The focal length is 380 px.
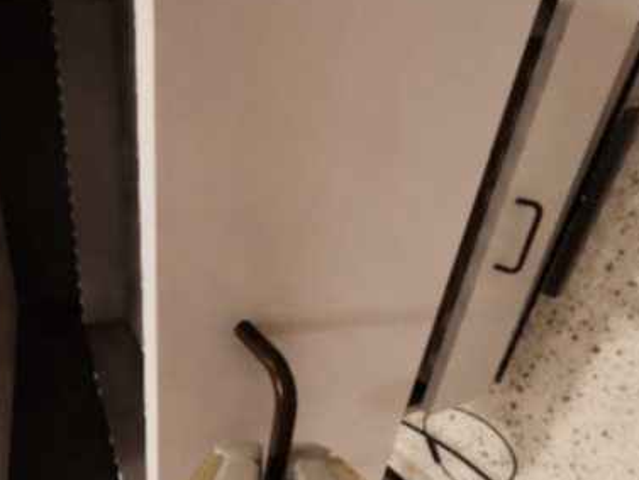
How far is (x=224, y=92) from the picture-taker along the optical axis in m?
0.103

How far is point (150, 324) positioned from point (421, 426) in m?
0.926

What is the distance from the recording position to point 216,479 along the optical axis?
0.305ft

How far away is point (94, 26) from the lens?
500 millimetres

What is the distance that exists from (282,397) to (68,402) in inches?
20.69

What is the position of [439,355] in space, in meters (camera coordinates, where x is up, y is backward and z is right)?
(-0.181, -0.598, 0.167)

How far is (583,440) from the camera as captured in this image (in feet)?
2.167

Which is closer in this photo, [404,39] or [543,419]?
[404,39]

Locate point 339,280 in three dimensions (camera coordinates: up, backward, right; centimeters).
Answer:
(-1.7, -14.8, 0.5)

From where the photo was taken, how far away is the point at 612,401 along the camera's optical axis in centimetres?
63.8

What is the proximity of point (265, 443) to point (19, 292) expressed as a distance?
2.585ft

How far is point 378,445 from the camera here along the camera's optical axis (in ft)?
0.670

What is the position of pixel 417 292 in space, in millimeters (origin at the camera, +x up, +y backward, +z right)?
(-26, -180, 39)

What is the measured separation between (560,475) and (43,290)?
102.1cm

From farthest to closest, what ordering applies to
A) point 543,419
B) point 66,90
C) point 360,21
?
point 543,419
point 66,90
point 360,21

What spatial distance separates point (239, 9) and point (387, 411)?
182 millimetres

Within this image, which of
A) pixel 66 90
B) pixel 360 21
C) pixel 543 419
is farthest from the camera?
pixel 543 419

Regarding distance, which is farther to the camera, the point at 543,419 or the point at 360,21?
the point at 543,419

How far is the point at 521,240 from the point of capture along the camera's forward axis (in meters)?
0.587

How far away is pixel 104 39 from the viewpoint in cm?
51.1

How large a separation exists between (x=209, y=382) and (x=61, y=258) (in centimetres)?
76.8

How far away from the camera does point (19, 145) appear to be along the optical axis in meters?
0.627

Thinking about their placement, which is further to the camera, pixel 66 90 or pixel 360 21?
pixel 66 90
